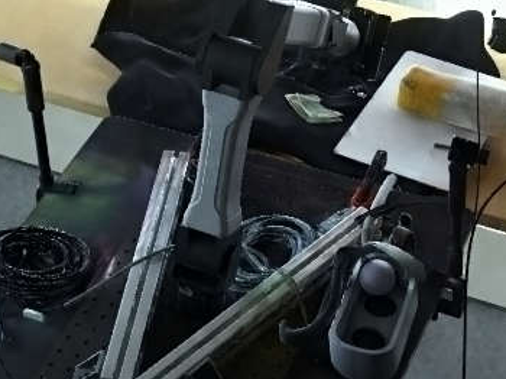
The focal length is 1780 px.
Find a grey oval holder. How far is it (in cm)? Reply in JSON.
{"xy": [359, 347], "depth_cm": 226.3}
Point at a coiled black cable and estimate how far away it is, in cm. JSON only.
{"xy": [80, 281], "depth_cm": 241.9}
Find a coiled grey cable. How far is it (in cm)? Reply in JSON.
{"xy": [310, 233], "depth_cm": 250.8}
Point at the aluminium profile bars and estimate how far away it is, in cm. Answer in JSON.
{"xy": [232, 329], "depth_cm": 231.5}
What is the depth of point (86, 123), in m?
3.865
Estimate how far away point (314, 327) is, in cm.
231.3
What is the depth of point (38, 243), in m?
2.496
